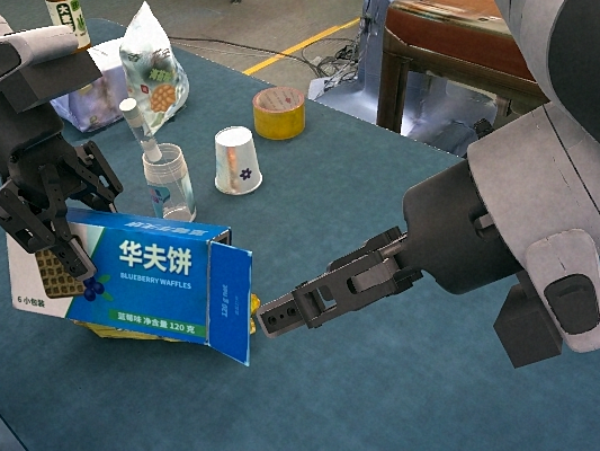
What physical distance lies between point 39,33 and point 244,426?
1.324 feet

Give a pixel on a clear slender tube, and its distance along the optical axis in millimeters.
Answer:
[136,123], 636 millimeters

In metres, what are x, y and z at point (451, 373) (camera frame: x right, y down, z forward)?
(0.164, 0.160, 0.585)

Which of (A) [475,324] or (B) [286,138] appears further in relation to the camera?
(B) [286,138]

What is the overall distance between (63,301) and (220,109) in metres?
0.598

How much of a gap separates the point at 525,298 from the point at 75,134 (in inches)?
34.47

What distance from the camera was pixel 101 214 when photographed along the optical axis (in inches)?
20.38

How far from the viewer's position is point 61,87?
42.7 centimetres

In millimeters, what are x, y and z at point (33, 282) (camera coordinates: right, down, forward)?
(-256, 55, 514)

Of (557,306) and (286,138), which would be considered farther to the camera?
(286,138)

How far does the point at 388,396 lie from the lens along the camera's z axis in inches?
22.34

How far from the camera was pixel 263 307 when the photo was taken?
0.356m

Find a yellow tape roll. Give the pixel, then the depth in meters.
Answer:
(279,121), 0.916 meters

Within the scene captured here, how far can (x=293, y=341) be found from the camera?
62.4 centimetres

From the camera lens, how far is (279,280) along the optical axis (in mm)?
695

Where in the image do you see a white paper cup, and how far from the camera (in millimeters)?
(239,142), 794 millimeters

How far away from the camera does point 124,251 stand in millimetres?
477

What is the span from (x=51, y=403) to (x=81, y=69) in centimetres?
35.3

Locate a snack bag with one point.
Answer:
(163, 82)

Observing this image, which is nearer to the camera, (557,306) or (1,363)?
(557,306)

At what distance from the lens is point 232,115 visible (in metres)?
1.008
